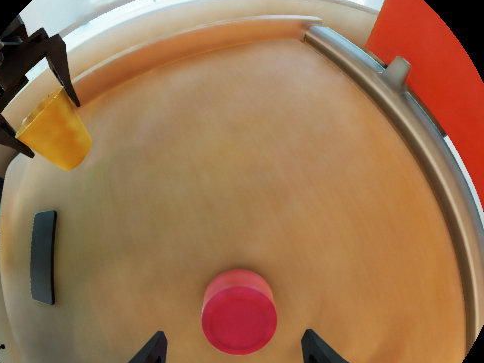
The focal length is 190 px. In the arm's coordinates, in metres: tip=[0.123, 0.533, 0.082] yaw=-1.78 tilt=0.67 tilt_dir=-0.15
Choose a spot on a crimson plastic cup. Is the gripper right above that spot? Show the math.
Crimson plastic cup: pixel (238, 325)
Where the gripper would land: (235, 329)
Gap right in the image ≈ 0.001 m
Gap up in the image ≈ 0.003 m
Image right, in the arm's axes = (cos(yaw), sin(yaw)) = (cos(-1.78), sin(-1.78)) = (-0.208, -0.978)
Image up, in the arm's axes = (-sin(yaw), cos(yaw)) = (0.978, -0.208)
Move = gap right × image right + gap up × image up = 0.001 × (-0.208, -0.978) + 0.003 × (0.978, -0.208) = (0.003, -0.002) m
Target = tip + move = (0.123, 0.533) + (0.003, -0.002) = (0.126, 0.531) m
Length of the move = √(0.003² + (-0.002)²) = 0.004 m
Lined up (within 0.02 m)? 0.004 < 0.02, so yes
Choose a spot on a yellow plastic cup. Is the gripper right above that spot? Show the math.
Yellow plastic cup: pixel (52, 127)
Where the gripper would land: (235, 329)
Gap right in the image ≈ -0.174 m
Gap up in the image ≈ 0.155 m
Image right, in the arm's axes = (cos(yaw), sin(yaw)) = (cos(-1.78), sin(-1.78)) = (-0.208, -0.978)
Image up, in the arm's axes = (-sin(yaw), cos(yaw)) = (0.978, -0.208)
Move = gap right × image right + gap up × image up = -0.174 × (-0.208, -0.978) + 0.155 × (0.978, -0.208) = (0.188, 0.138) m
Target = tip + move = (0.123, 0.533) + (0.188, 0.138) = (0.311, 0.671) m
Length of the move = √(0.188² + 0.138²) = 0.233 m
Lined up (within 0.02 m)? 0.233 ≥ 0.02, so no
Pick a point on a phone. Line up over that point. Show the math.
Phone: pixel (47, 225)
Where the gripper would land: (235, 329)
Gap right in the image ≈ -0.310 m
Gap up in the image ≈ 0.082 m
Image right, in the arm's axes = (cos(yaw), sin(yaw)) = (cos(-1.78), sin(-1.78)) = (-0.208, -0.978)
Image up, in the arm's axes = (-sin(yaw), cos(yaw)) = (0.978, -0.208)
Move = gap right × image right + gap up × image up = -0.310 × (-0.208, -0.978) + 0.082 × (0.978, -0.208) = (0.145, 0.286) m
Target = tip + move = (0.123, 0.533) + (0.145, 0.286) = (0.268, 0.819) m
Length of the move = √(0.145² + 0.286²) = 0.321 m
Lined up before the move (within 0.02 m)? 0.321 ≥ 0.02, so no
